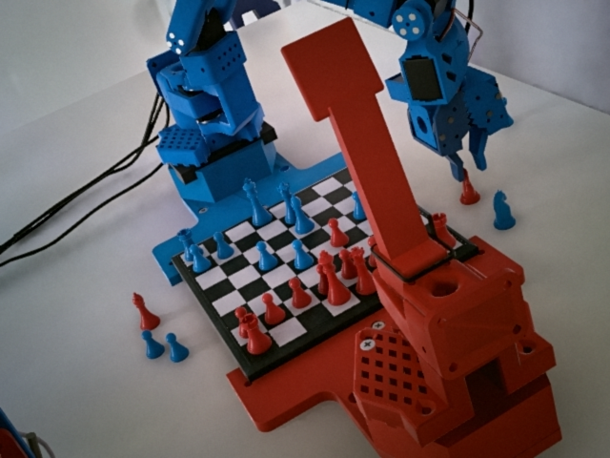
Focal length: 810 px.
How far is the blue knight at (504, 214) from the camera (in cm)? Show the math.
Actual size ≈ 2.8 cm
Edge pixels: (504, 192), (504, 229)
Apparent size = 229 - 192 = 37 px
Distance = focal length × actual size / apparent size = 810 × 2.8 / 37 = 61.3 cm
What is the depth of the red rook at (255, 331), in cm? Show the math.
Actual size ≈ 2.8 cm
Edge pixels: (249, 314), (262, 352)
Apparent size = √((262 - 249)² + (352 - 314)²) = 40 px
Distance = focal length × actual size / apparent size = 810 × 2.8 / 40 = 56.7 cm
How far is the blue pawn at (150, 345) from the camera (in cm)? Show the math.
Actual size ≈ 2.1 cm
Edge pixels: (141, 335), (160, 356)
Apparent size = √((160 - 141)² + (356 - 335)²) = 28 px
Distance = focal length × actual size / apparent size = 810 × 2.1 / 28 = 60.8 cm
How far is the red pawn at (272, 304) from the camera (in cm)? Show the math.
Actual size ≈ 2.2 cm
Edge pixels: (271, 293), (276, 323)
Apparent size = √((276 - 271)² + (323 - 293)²) = 30 px
Distance = focal length × actual size / apparent size = 810 × 2.2 / 30 = 59.4 cm
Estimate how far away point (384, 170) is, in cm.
40.7
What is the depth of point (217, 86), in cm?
70.7
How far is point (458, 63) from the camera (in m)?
0.589
